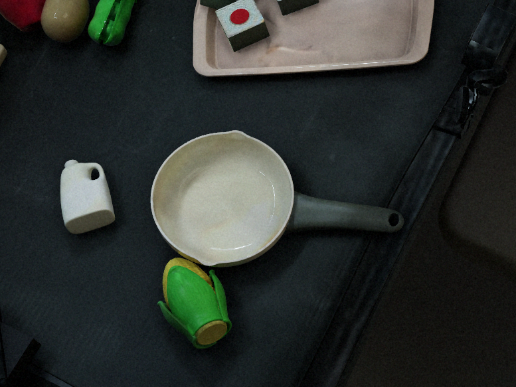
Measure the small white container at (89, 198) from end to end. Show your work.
Actual span ≈ 6.5 cm
Opposite edges: (77, 161), (91, 230)
Span in pixels = √((91 − 77)² + (230 − 161)²) = 70 px
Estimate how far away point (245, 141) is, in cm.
78.3
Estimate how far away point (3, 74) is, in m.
0.906
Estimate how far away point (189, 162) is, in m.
0.788
